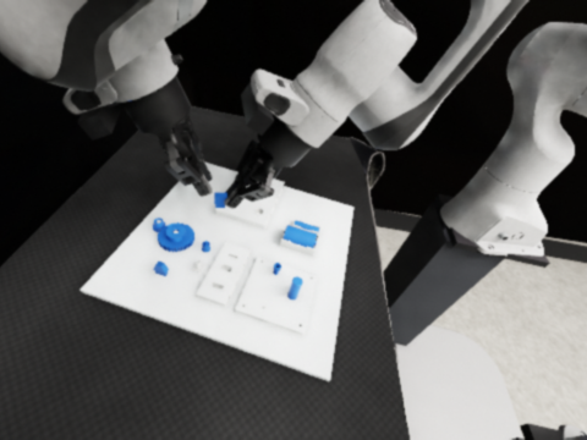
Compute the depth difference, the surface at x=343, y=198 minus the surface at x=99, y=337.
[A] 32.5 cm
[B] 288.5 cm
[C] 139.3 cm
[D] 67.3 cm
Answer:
A
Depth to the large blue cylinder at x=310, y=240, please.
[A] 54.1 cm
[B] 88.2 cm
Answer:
A
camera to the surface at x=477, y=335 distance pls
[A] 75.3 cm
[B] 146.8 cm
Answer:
B
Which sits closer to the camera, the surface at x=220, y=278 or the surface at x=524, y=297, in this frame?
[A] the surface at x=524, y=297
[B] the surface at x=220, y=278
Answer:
B
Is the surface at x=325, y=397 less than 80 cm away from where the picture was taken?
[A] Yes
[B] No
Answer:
A
